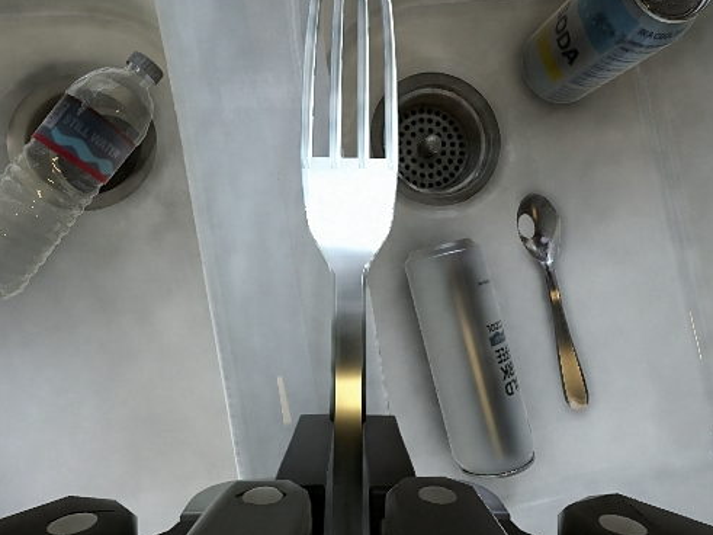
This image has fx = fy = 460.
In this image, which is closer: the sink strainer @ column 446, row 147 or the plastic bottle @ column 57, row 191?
The plastic bottle

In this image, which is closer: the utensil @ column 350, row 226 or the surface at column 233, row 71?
The utensil @ column 350, row 226

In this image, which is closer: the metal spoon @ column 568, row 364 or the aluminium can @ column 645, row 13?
The aluminium can

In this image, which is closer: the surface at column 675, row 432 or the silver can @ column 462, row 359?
The silver can @ column 462, row 359

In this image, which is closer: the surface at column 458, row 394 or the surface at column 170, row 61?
The surface at column 170, row 61

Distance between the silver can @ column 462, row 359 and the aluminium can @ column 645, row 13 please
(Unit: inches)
9.2in

